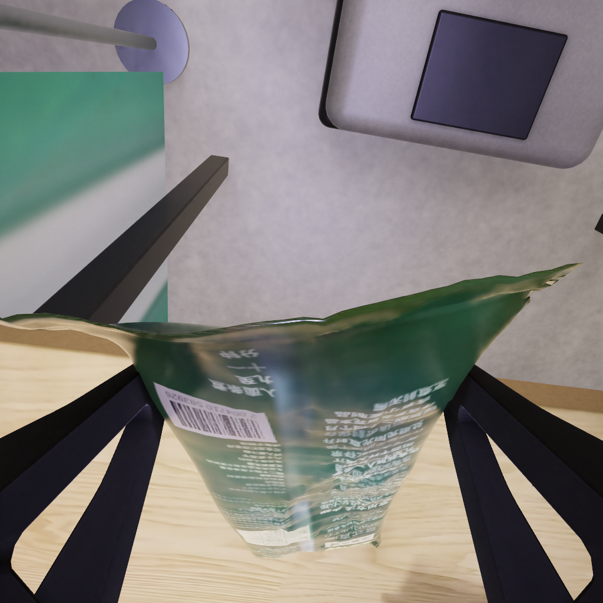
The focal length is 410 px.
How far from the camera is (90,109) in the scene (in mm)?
416

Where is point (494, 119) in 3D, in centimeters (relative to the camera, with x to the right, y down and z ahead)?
(31.4, -29.5, 66.5)

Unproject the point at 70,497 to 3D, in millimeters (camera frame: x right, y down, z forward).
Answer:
(-164, 139, 291)

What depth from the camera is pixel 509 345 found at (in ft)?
3.682

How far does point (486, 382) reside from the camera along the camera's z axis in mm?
93

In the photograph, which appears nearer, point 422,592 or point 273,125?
point 422,592

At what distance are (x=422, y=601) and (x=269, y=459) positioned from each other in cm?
33.6

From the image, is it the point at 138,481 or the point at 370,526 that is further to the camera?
the point at 370,526

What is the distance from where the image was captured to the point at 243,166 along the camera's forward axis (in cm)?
89.6

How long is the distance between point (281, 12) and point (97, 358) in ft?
2.559

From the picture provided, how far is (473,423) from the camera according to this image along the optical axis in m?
0.105

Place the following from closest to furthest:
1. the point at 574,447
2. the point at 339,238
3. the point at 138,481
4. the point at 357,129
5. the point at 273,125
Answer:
the point at 574,447 → the point at 138,481 → the point at 357,129 → the point at 273,125 → the point at 339,238

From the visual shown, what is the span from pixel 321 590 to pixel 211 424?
0.328 metres

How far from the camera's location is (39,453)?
0.218ft

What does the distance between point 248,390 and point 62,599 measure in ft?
0.191

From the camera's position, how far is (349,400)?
84 millimetres

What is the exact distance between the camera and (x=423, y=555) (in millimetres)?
323
